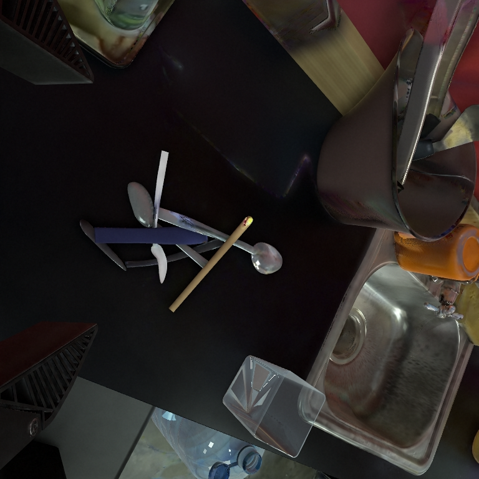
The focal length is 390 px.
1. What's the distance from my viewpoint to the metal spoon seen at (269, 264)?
481 millimeters.
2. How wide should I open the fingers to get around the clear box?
104 millimeters.
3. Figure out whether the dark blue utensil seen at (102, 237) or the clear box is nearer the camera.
The dark blue utensil.
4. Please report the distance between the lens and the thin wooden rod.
438 millimeters.
